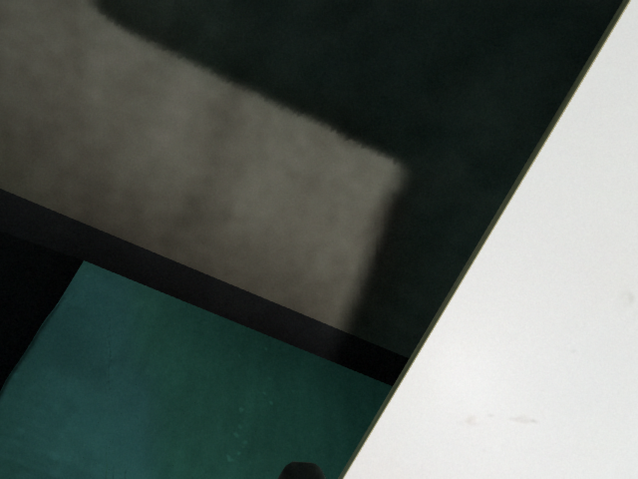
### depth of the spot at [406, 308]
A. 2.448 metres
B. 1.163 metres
B.

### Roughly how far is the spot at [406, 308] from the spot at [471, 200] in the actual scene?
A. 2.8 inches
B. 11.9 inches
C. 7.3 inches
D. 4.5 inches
C.

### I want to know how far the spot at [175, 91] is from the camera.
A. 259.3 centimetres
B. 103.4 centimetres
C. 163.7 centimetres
B.

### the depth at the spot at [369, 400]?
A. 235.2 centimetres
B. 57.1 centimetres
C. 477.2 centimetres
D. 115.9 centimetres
D.

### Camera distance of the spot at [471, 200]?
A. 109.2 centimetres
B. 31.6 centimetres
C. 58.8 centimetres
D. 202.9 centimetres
A.

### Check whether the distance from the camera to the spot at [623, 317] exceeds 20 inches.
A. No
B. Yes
A.

